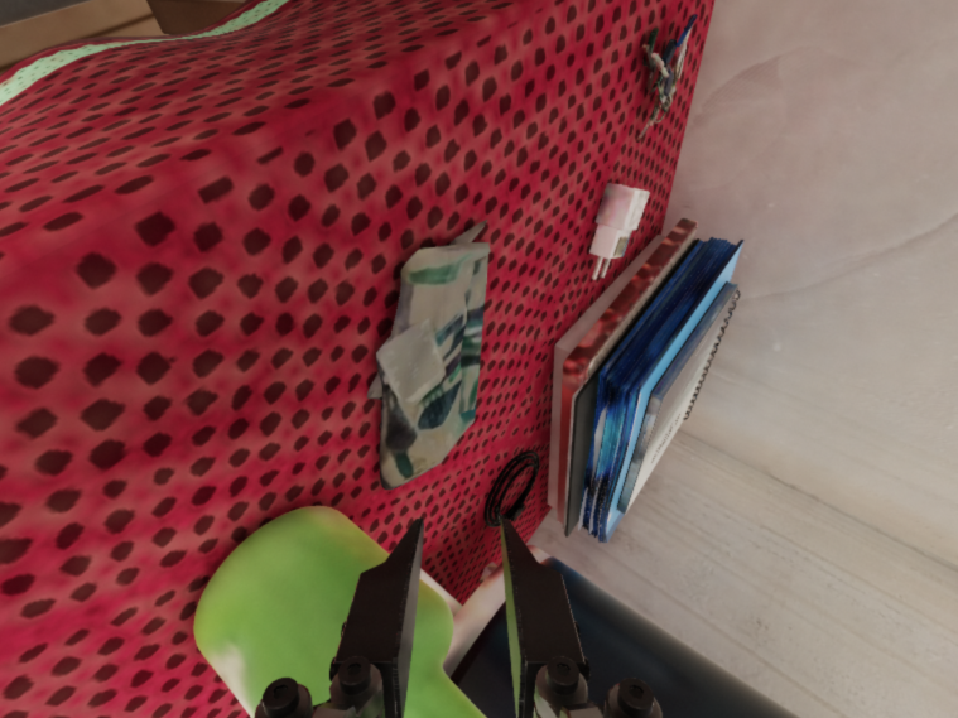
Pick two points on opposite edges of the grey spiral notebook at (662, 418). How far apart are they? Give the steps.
Actual span ~ 26.5 cm
Edge pixels: (622, 513), (715, 296)
Span in pixels = sqrt((715 - 622)**2 + (513 - 296)**2) = 236 px
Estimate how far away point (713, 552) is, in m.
0.662
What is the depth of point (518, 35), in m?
0.205
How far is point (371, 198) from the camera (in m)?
0.181
